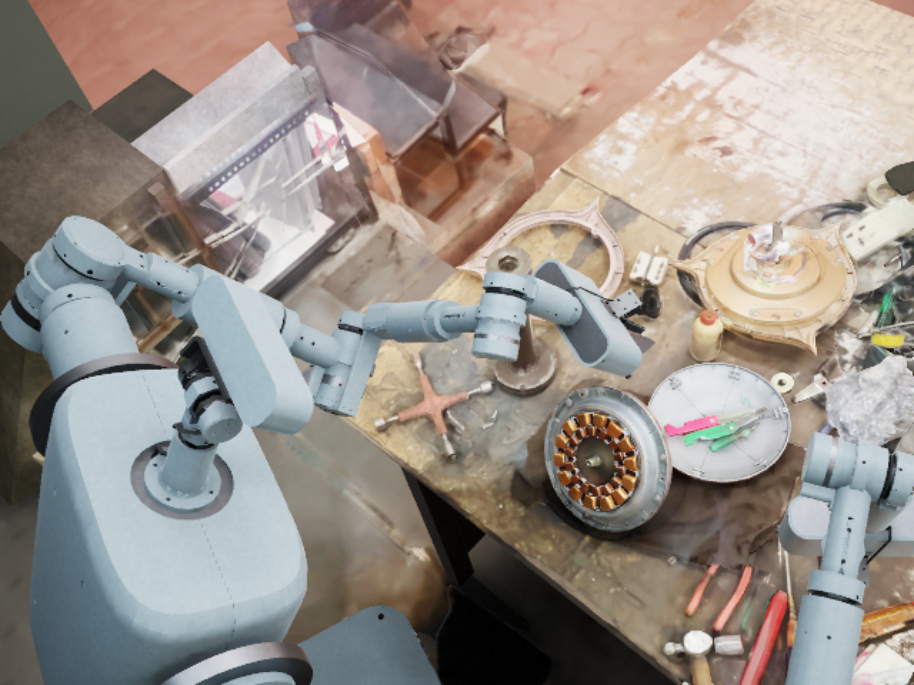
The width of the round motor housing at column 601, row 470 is 0.21 meters.
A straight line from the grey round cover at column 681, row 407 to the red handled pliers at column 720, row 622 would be 0.33 meters long.
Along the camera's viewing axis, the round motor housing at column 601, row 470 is 1.32 meters out.
